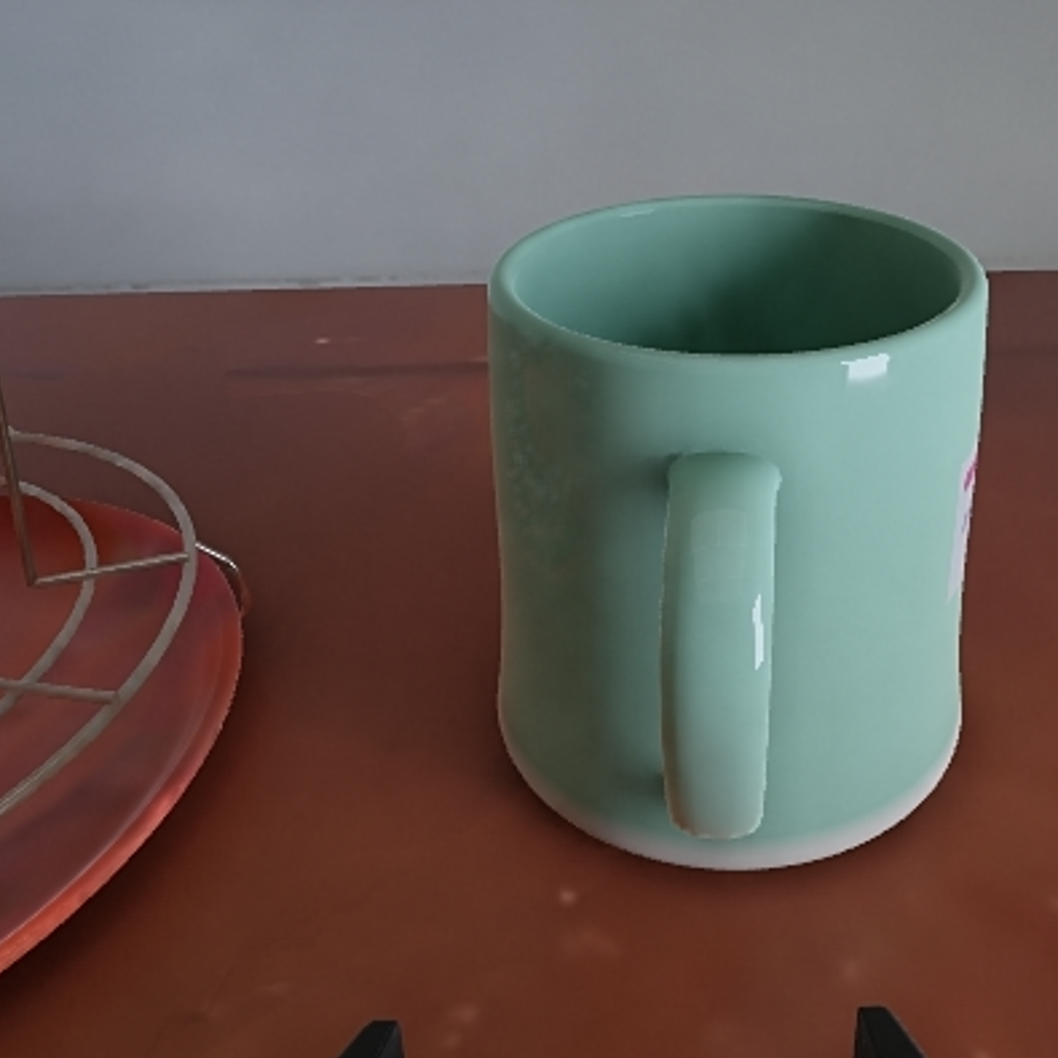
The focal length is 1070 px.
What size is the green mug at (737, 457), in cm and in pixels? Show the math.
Physical size ≈ 13.0 cm
Edges: (737, 195), (737, 869)
Size in pixels = 869 - 195 = 674 px
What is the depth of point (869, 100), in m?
0.424
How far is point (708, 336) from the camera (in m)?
0.234
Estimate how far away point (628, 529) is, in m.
0.164
